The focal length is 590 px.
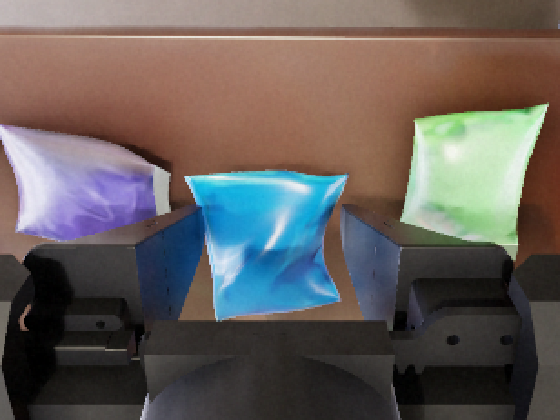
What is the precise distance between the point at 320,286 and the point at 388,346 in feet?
0.363

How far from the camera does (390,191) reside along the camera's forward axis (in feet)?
0.826

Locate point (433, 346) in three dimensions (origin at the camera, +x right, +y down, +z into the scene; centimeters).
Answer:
(3.5, 3.1, 13.6)

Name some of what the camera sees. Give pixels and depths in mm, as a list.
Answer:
- small bright blue bag (270, 211): 208 mm

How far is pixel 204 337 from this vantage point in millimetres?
120

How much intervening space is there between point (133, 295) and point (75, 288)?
1.5 cm

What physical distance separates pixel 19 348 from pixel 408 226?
10.5cm

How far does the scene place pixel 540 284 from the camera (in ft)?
0.429

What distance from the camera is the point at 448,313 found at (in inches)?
5.23

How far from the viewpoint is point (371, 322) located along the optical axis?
0.405 feet

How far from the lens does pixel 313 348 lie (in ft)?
0.384

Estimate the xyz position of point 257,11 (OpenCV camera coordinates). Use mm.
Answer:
(-33, -289, 833)

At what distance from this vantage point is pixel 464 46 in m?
0.221

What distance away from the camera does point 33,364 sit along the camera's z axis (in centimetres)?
14.7
